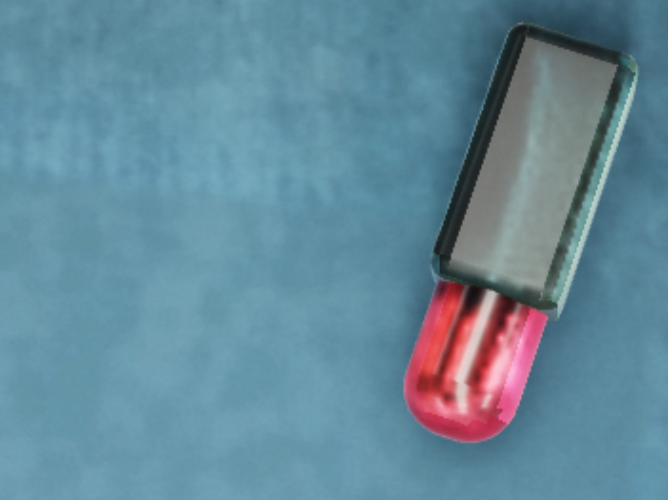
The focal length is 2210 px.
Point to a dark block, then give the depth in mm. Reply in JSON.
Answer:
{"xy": [524, 154], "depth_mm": 567}

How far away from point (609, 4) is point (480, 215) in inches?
3.29

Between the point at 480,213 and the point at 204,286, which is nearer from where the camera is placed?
the point at 480,213

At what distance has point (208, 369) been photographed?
0.60 m

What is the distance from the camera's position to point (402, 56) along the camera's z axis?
0.61 meters

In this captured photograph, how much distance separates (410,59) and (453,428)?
0.359 feet

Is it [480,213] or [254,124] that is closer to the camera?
[480,213]

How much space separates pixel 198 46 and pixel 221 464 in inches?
4.62

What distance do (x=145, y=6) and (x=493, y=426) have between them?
0.516 feet

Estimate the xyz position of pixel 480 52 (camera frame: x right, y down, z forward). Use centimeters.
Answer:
(4.1, -5.5, 61.1)

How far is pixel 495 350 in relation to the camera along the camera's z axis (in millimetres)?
563

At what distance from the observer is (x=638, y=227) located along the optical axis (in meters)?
0.60

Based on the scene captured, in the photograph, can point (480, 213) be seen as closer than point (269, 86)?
Yes

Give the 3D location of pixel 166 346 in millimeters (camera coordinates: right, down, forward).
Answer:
(-46, 27, 604)

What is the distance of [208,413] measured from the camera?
59.9 centimetres

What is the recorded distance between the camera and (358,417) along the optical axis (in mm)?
596

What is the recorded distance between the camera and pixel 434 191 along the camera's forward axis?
605mm

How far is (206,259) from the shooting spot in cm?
60.7
